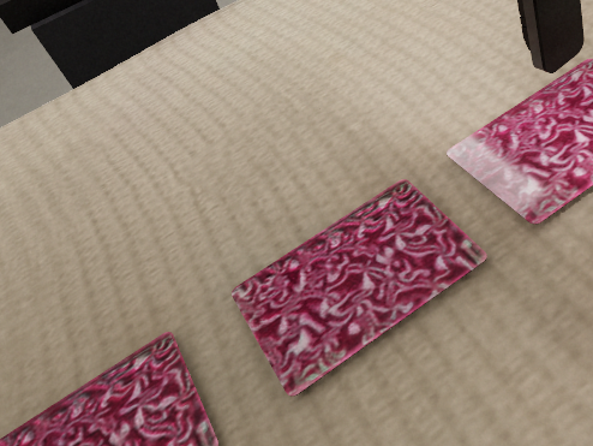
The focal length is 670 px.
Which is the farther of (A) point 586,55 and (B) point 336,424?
(A) point 586,55

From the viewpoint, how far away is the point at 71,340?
29.5 cm

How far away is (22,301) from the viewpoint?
32.3cm

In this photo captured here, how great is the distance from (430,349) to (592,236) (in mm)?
72

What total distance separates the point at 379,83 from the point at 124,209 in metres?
0.14

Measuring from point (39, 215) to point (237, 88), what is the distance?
122mm

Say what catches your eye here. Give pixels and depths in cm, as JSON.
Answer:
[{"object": "pink patterned card", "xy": [537, 167], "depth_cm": 26.2}]

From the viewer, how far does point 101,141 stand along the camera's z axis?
1.283ft

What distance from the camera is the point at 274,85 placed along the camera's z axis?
371 millimetres

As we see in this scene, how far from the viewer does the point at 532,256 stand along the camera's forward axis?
240 millimetres

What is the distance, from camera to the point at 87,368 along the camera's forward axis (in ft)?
0.92

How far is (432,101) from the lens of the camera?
316 mm

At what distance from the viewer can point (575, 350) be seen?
0.696 feet

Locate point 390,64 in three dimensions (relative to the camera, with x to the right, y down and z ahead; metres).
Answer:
(0.050, -0.085, 0.348)

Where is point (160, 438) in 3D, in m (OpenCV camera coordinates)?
(-0.045, 0.072, 0.245)

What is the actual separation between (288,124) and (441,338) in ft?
0.50

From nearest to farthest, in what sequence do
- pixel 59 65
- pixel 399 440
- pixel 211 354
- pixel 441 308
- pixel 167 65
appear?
pixel 399 440
pixel 441 308
pixel 211 354
pixel 167 65
pixel 59 65

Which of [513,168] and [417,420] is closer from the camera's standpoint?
[417,420]
